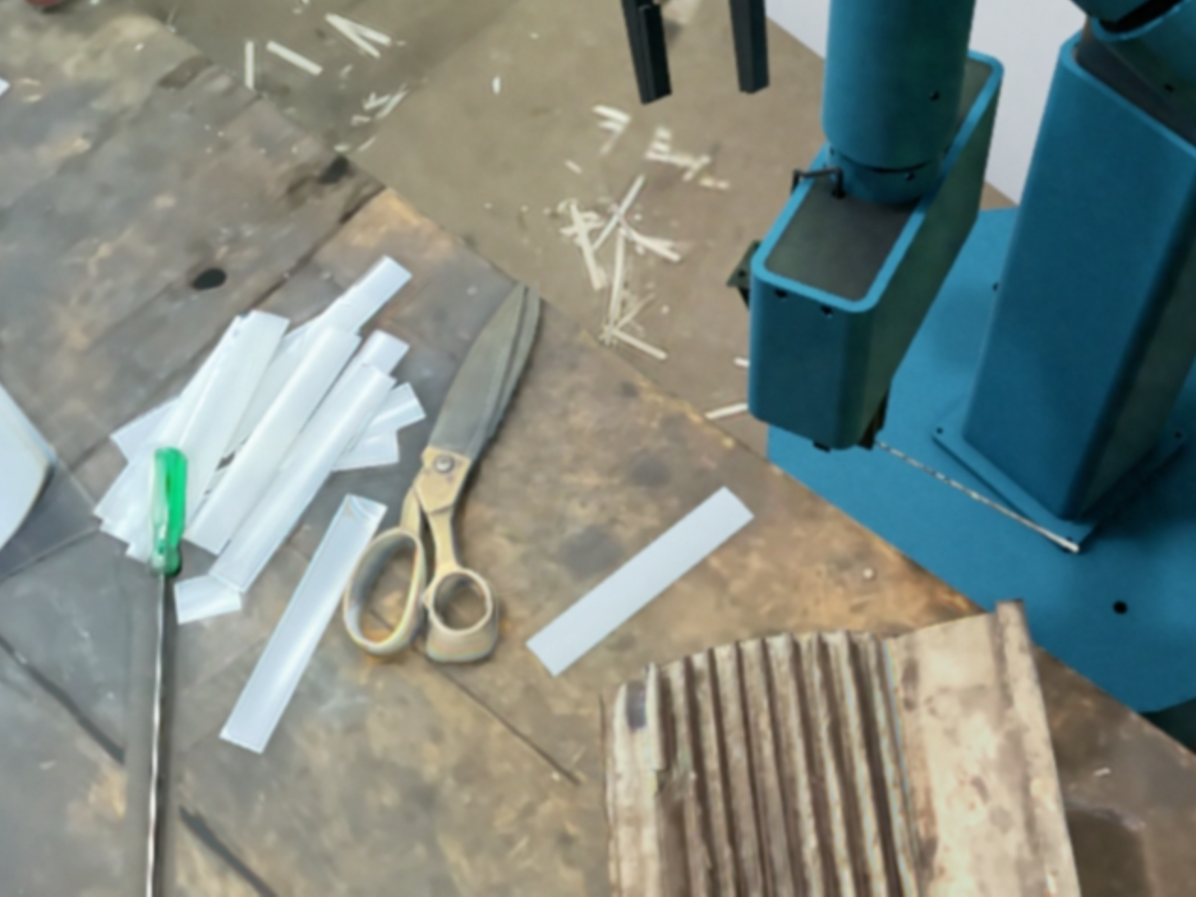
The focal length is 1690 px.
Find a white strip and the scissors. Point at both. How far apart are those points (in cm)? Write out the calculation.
White strip: at (280, 423), depth ~ 92.8 cm
Scissors: at (477, 425), depth ~ 92.3 cm
Offset in the image plane ~ 10.8 cm
Depth offset = 92.8 - 92.3 = 0.5 cm
Straight-line distance = sqrt(offset in the image plane**2 + depth offset**2) = sqrt(10.8**2 + 0.5**2) = 10.8 cm
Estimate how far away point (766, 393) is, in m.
0.635
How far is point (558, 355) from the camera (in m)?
0.953
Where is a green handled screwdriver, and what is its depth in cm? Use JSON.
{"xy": [162, 466], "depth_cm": 90.4}
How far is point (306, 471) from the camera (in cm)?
91.4
